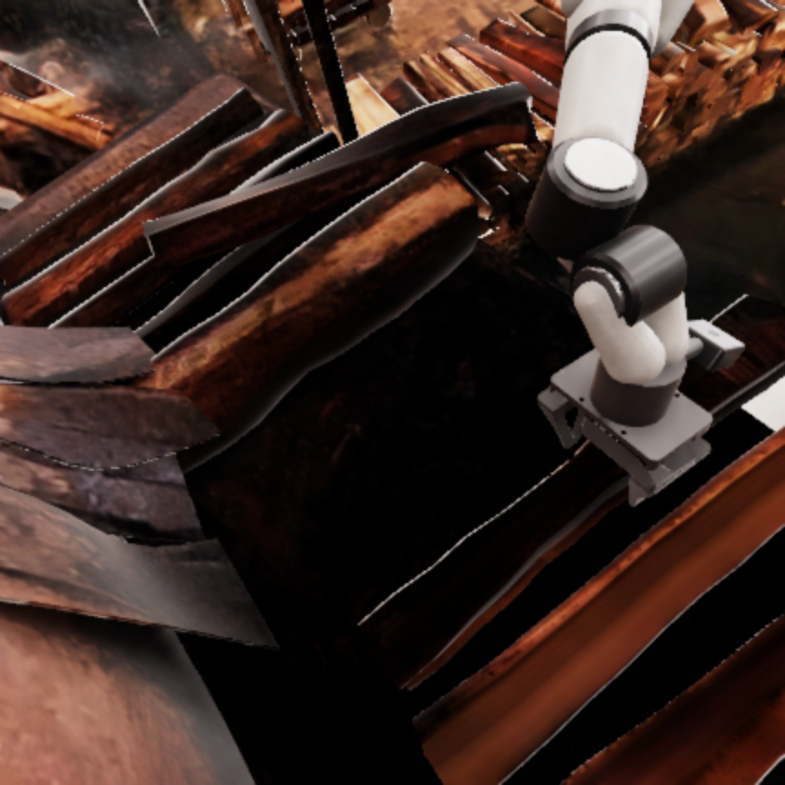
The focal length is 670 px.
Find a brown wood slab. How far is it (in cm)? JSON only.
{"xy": [100, 202], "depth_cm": 99.0}
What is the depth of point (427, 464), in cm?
65.4
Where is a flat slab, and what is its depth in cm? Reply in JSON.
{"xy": [520, 551], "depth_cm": 54.6}
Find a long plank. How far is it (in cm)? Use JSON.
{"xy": [684, 547], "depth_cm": 53.9}
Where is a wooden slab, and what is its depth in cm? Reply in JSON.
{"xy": [271, 202], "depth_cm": 82.5}
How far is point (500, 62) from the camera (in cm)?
167.8
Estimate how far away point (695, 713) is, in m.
0.47
